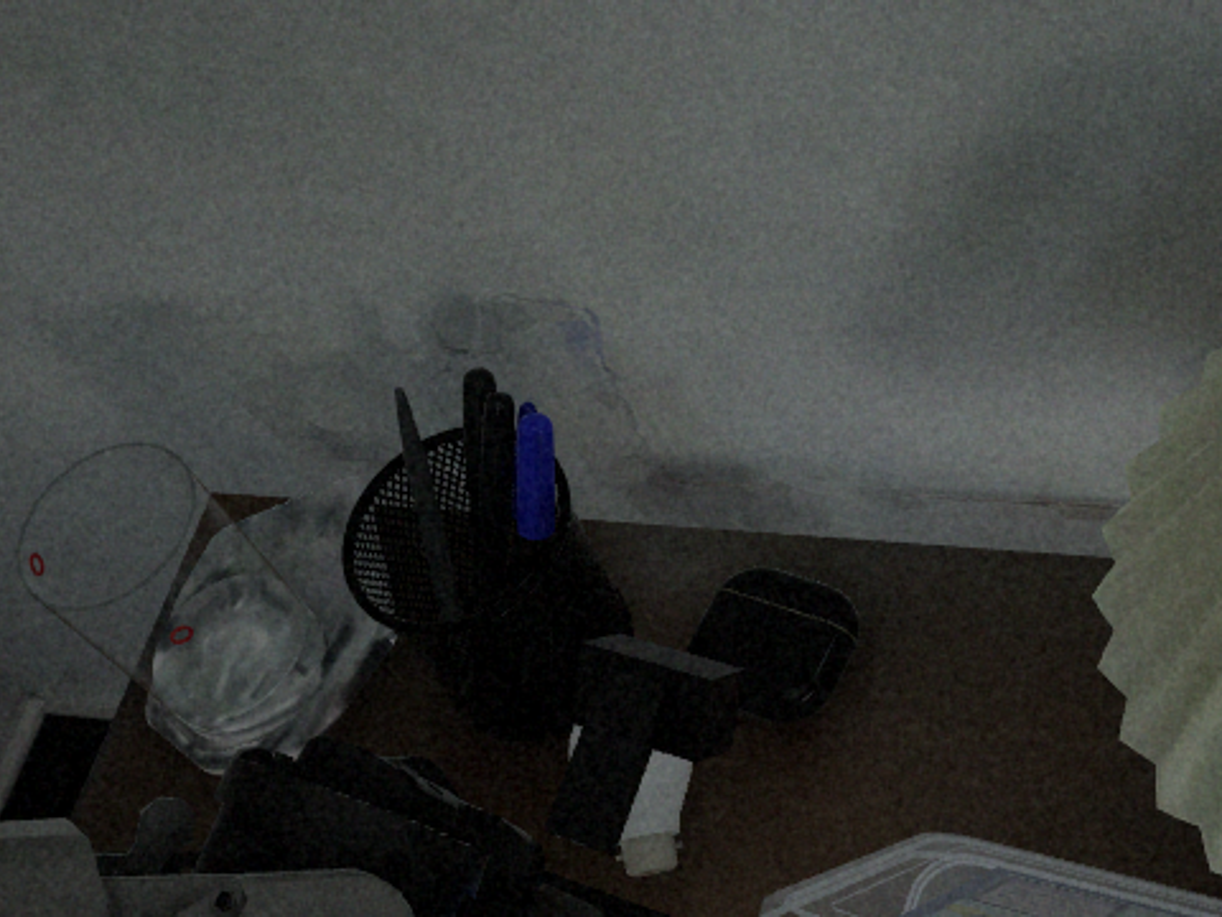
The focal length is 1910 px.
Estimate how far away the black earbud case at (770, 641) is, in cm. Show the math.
Actual size ≈ 5.9 cm
Endpoints: (706, 609), (842, 676)
Size in the image = √((842 − 706)² + (676 − 609)²) = 152 px
Distance from the camera = focal length × actual size ÷ size in the image = 1910 × 5.9 ÷ 152 = 74.1 cm
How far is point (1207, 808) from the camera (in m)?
0.505
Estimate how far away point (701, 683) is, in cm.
52.9
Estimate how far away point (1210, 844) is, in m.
0.504
